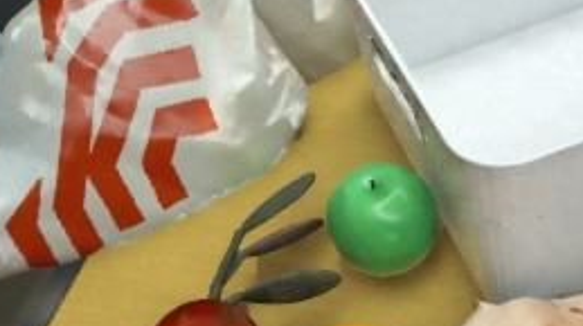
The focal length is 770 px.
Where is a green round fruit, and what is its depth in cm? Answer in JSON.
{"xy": [361, 216], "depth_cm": 50.9}
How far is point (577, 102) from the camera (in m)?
0.63
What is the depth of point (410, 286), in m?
0.54
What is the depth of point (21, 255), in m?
0.62
